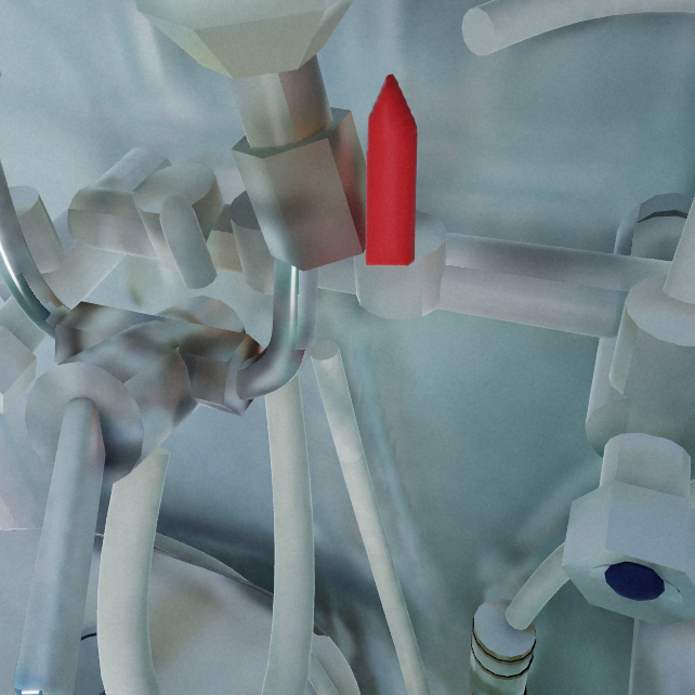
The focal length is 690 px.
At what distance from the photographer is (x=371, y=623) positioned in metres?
0.582

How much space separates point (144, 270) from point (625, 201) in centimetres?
26.5

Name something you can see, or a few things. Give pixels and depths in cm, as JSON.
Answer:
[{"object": "valve knob", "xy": [627, 539], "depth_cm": 18.9}]

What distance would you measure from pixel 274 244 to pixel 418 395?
0.805ft

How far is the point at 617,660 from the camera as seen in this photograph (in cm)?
48.3

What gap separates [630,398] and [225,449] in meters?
0.344

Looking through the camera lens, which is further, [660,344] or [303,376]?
[303,376]

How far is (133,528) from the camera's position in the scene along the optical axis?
8.26 inches

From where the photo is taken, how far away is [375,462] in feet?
1.457

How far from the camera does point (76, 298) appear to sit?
0.969 feet

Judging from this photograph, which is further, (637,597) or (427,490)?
(427,490)

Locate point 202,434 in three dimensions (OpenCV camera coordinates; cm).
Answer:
(-10.5, 6.2, 49.9)

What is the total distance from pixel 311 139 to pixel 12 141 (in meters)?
0.312

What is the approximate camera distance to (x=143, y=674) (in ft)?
0.696

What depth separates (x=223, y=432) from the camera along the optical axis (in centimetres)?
48.7

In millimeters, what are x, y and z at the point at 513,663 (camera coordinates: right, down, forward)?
(90, 174, 413)

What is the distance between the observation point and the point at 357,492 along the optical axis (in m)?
0.376

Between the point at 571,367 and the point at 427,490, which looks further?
the point at 427,490
